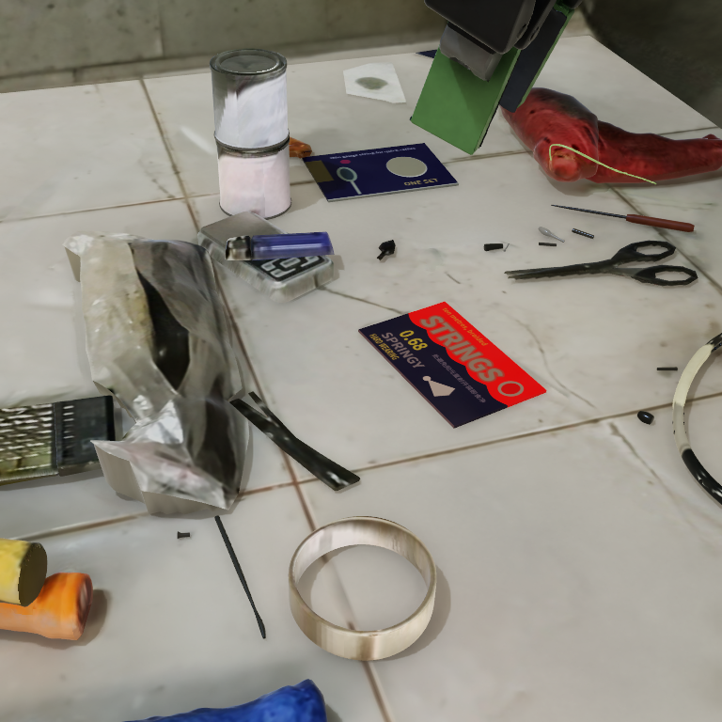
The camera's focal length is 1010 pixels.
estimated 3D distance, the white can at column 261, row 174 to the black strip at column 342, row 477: 13.6 inches
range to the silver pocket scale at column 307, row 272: 32.2 inches
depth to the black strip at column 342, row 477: 25.5 inches
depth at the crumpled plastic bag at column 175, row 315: 28.8 inches
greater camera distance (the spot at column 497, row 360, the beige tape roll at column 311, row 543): the spot at column 497, row 360
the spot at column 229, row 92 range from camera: 33.3 inches
